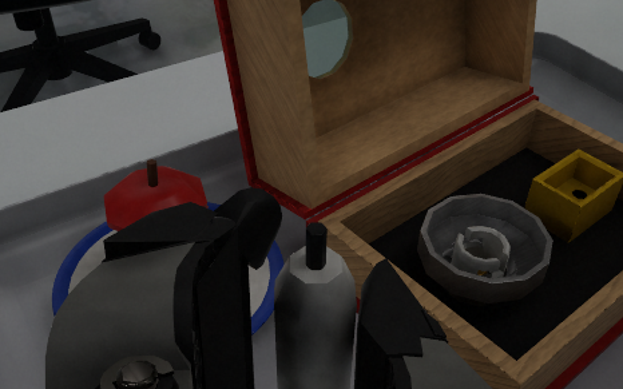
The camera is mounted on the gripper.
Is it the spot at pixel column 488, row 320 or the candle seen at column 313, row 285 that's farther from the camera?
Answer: spot at pixel column 488, row 320
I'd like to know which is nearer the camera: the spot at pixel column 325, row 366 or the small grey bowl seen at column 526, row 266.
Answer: spot at pixel column 325, row 366
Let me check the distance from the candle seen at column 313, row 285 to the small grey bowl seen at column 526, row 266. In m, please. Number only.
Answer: 0.192
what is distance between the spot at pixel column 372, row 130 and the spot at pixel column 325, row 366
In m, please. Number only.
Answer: 0.213
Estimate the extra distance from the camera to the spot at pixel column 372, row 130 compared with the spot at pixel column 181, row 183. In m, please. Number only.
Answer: 0.078
